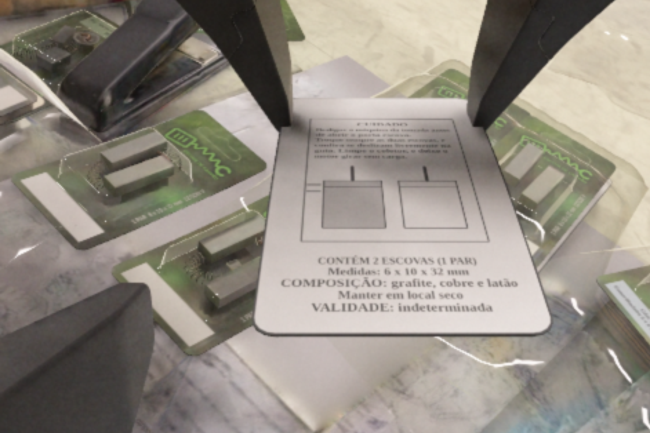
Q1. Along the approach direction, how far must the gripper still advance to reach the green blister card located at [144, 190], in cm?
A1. The gripper's remaining advance to be level with the green blister card located at [144, 190] is 21.9 cm.

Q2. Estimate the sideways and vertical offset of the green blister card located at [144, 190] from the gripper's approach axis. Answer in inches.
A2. The sideways and vertical offset from the gripper's axis to the green blister card located at [144, 190] is 3.9 in to the left and 2.3 in down.

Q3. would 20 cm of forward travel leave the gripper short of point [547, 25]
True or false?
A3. False.

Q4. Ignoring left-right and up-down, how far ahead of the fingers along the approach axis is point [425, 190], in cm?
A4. In the pointing direction, the distance still to close between the jaws and point [425, 190] is 6.8 cm.

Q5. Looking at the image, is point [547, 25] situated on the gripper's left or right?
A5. To grasp point [547, 25], the jaws have to slide right.

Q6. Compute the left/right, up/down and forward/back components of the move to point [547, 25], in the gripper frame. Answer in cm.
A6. The hand-frame displacement from the fingertips to point [547, 25] is 3.4 cm to the right, 3.3 cm up and 7.2 cm forward.

